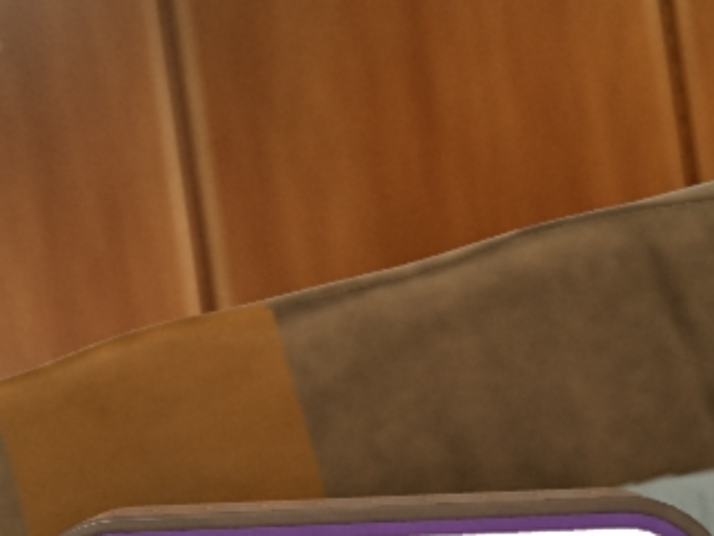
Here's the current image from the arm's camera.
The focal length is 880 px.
Check if the point at (x=150, y=376) is closer to camera than the point at (x=401, y=239). yes
Check if the point at (x=256, y=76) is closer to camera than the point at (x=85, y=494). no
How far do you reckon the point at (x=508, y=65) is from the point at (x=401, y=239), in metres? 0.062
What distance is the point at (x=259, y=219) from the camera at, in metres? 0.273
depth of the point at (x=508, y=65)
Use metres. 0.279
